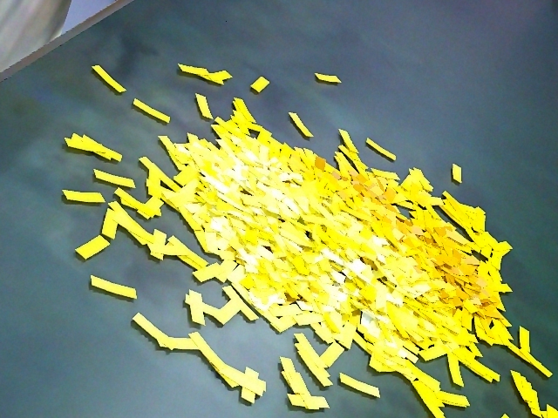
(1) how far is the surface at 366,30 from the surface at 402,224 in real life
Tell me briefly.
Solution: approx 18.0 cm
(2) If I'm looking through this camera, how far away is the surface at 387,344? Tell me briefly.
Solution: Somewhere near 44.0 cm.
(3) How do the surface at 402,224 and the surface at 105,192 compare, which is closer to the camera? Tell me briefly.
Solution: Going with the surface at 105,192.
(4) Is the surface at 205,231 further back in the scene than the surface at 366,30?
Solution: nope
